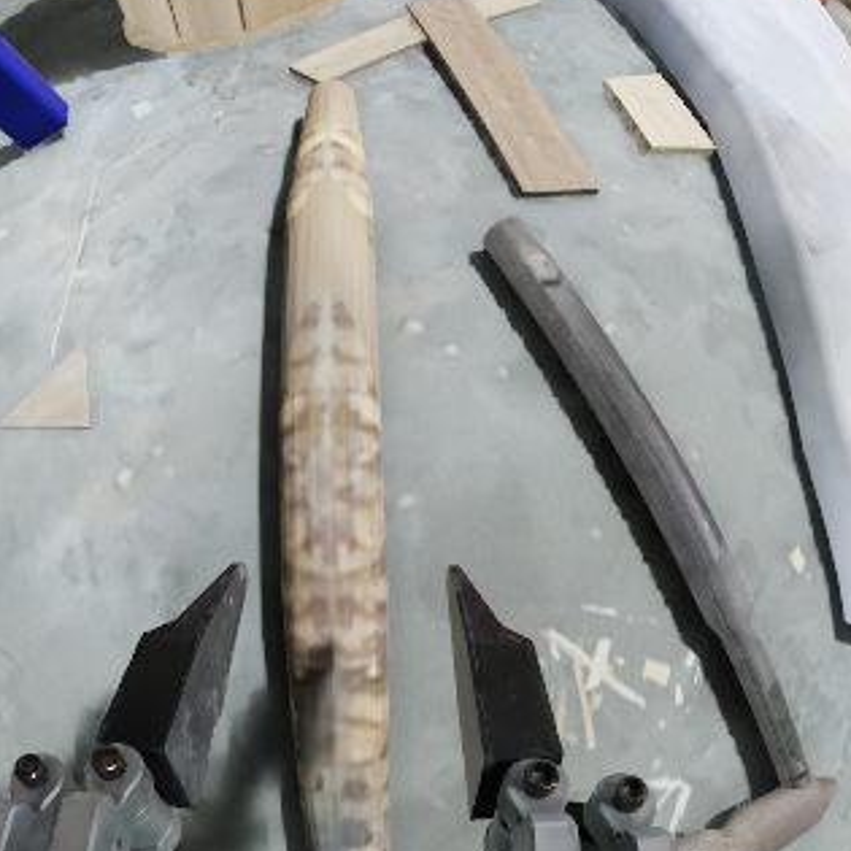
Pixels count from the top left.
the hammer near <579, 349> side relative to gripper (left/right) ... right
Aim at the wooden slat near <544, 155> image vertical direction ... up
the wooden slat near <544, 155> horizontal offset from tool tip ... right 9.9cm
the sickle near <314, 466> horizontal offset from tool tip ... left 1.6cm
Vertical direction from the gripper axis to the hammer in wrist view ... up
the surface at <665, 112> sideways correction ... right 19.7cm
